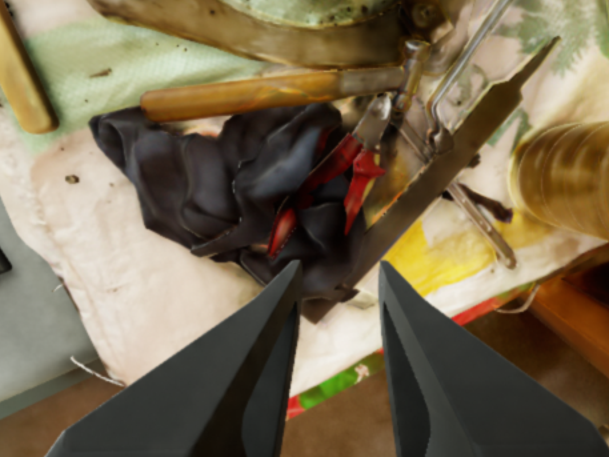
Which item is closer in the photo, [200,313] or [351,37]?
[351,37]

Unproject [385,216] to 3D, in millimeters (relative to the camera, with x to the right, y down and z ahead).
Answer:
(70, -13, 232)

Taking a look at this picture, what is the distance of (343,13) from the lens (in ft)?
0.657

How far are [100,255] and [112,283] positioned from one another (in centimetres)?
2.3

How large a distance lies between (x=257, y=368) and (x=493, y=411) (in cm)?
4.4

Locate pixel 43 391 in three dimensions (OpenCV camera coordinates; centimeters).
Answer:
(-42.3, 26.0, 66.0)

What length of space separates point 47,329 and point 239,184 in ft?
1.041

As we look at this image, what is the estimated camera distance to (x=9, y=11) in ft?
0.701

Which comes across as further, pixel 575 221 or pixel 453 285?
pixel 453 285

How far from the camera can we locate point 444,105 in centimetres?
21.3

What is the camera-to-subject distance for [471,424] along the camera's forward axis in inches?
1.67

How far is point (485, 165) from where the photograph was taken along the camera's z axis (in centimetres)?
22.5

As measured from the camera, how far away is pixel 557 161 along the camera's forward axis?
0.177 m

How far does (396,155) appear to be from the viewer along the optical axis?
227 millimetres

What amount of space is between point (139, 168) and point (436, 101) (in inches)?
8.53

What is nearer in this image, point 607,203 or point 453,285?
point 607,203

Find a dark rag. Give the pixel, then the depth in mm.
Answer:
(184,209), 225 mm

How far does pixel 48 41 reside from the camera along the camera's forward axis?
21.9cm
